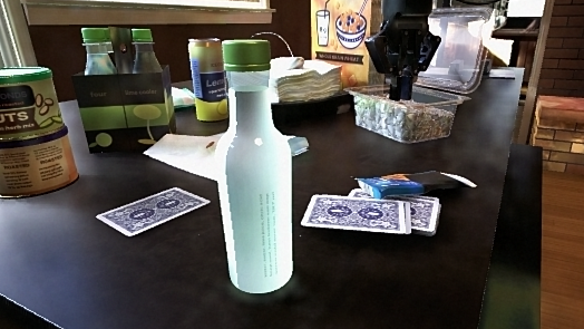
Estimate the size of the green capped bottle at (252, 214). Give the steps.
Actual size: about 14.4 cm
Opposite edges: (251, 72), (254, 293)
Apparent size = sqrt((254 - 251)^2 + (293 - 72)^2) = 221 px
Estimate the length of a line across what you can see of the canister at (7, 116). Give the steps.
Actual size: about 5.6 cm
Opposite edges: (5, 83), (10, 141)
Apparent size = sqrt((10 - 5)^2 + (141 - 83)^2) = 58 px
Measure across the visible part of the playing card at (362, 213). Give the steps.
Actual size: about 8.8 cm
Opposite edges: (306, 209), (404, 217)
Apparent size = sqrt((404 - 306)^2 + (217 - 209)^2) = 98 px
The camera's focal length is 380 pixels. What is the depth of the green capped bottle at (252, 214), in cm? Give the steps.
Distance = focal length * actual size / apparent size = 380 * 14.4 / 221 = 24.8 cm
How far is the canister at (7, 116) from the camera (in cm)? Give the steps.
Distance = focal length * actual size / apparent size = 380 * 5.6 / 58 = 36.7 cm
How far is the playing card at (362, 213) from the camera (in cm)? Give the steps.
Distance = focal length * actual size / apparent size = 380 * 8.8 / 98 = 34.1 cm
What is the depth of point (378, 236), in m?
0.338
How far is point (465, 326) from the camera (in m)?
0.239
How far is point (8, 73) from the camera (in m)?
0.398
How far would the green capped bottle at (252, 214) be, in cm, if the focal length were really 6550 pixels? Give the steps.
Distance = focal length * actual size / apparent size = 6550 * 14.4 / 221 = 426.8 cm
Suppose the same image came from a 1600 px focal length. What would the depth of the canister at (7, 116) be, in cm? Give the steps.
Distance = focal length * actual size / apparent size = 1600 * 5.6 / 58 = 154.5 cm
